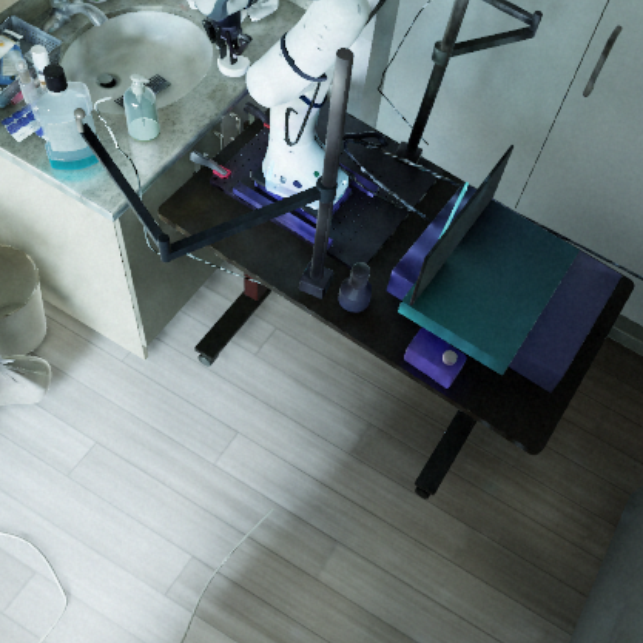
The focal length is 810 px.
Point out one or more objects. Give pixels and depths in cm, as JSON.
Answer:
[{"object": "teal flat panel", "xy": [508, 253], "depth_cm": 190.2}, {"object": "waste bin", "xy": [10, 326], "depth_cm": 241.4}, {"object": "clear soap bottle", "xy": [139, 114], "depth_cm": 193.3}]

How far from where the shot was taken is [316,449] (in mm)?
2516

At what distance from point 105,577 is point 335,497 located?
0.670m

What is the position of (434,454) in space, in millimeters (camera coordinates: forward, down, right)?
(2437, 405, 345)

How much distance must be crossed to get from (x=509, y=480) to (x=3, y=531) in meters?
1.474

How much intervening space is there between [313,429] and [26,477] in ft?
2.725

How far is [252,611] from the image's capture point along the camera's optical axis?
2.261 meters

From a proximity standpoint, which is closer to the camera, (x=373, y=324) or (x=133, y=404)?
(x=373, y=324)

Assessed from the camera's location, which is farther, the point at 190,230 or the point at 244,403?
the point at 244,403

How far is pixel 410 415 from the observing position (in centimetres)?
259.6

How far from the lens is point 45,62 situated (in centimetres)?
198.9

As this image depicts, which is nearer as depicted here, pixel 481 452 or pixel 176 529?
pixel 176 529

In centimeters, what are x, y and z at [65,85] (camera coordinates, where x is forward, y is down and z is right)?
(176.8, -49.4, -53.1)

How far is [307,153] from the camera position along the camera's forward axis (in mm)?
1982

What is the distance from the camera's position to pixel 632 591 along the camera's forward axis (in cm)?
194.8

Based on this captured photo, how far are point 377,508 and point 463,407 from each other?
0.717 m

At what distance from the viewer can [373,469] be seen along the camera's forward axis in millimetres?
2495

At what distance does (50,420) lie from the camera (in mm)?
2507
